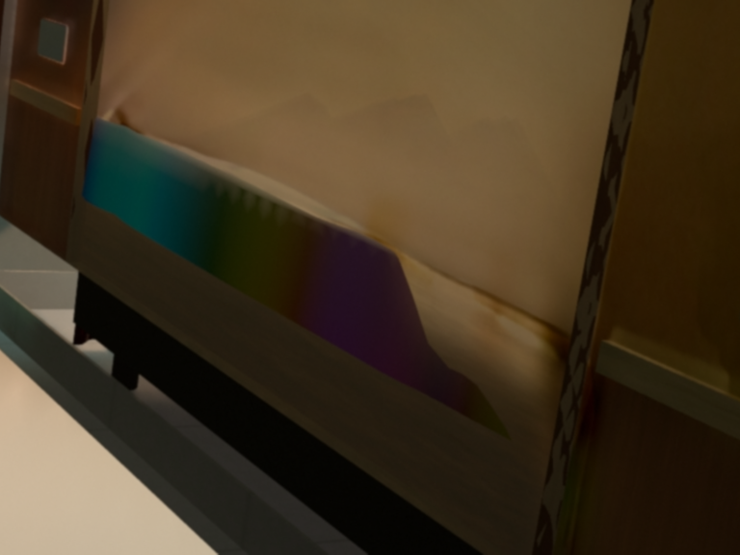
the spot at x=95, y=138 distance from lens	10 feet
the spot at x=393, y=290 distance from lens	7 feet
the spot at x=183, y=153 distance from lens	9 feet
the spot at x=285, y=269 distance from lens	8 feet
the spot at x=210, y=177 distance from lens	9 feet
